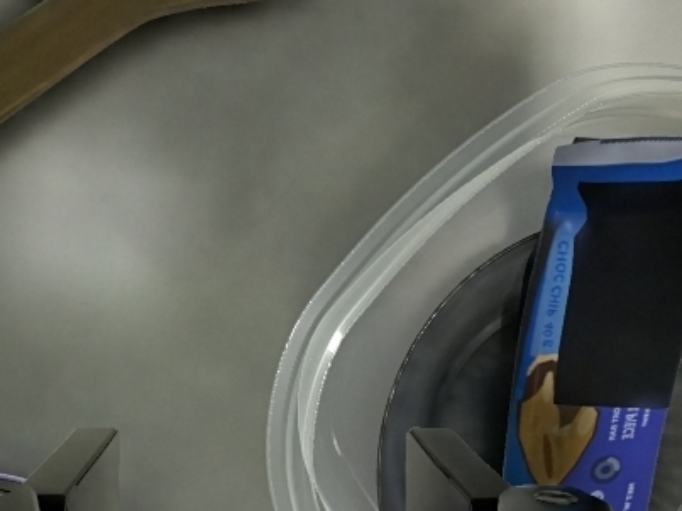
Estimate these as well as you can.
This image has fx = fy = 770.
fingertip-to-spot at pixel (632,203) distance: 119 millimeters
sideways alignment to the spot at pixel (616,29): right 109 millimeters
the spot at pixel (616,29) approach-axis distance ahead of gripper: 107 millimeters
Image up/down needed from the gripper axis for the spot at pixel (616,29): up
